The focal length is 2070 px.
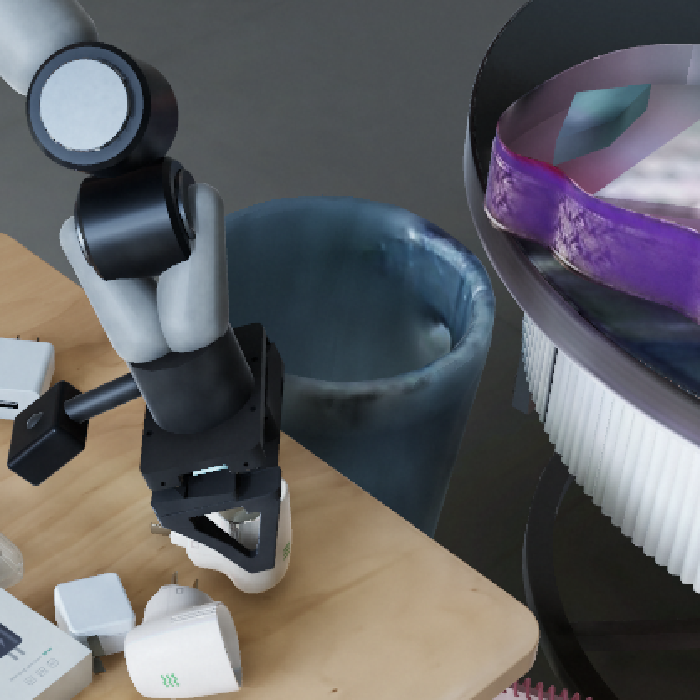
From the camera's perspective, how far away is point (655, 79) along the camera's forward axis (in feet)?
4.717

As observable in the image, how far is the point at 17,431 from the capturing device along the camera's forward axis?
1110 mm

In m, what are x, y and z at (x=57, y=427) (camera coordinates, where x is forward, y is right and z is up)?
(1.080, -0.153, -0.041)

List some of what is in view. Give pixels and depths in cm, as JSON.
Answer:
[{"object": "white plug", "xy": [164, 648], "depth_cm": 107.2}, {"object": "white charger box", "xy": [32, 674], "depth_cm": 107.4}, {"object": "white power adapter", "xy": [12, 370], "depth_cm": 125.6}]

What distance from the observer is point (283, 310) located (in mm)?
1697

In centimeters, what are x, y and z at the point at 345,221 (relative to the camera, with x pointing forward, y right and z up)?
(165.3, -0.3, 10.2)

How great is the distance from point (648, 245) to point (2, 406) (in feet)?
1.335

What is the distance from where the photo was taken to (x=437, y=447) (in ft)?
5.109

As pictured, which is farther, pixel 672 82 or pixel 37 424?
pixel 672 82

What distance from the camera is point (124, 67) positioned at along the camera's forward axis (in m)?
1.001

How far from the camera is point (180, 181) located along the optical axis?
3.393ft

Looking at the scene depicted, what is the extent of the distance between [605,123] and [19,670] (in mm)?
538

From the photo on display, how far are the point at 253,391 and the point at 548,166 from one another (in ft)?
1.015

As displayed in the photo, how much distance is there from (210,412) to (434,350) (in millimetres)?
618

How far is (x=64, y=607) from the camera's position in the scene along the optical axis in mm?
1110

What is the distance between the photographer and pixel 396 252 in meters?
1.654

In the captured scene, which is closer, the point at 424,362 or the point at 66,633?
the point at 66,633

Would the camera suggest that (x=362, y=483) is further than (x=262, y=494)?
Yes
